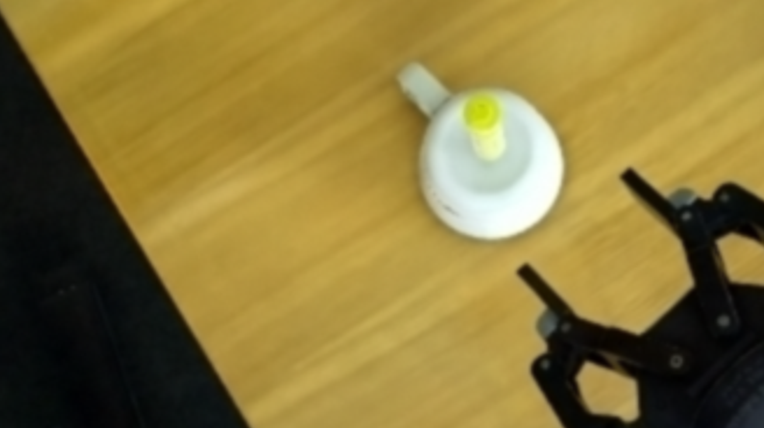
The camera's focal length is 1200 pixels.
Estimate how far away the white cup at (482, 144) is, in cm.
72.0
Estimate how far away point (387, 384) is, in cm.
77.9
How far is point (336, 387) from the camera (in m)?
0.78
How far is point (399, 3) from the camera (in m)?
0.82
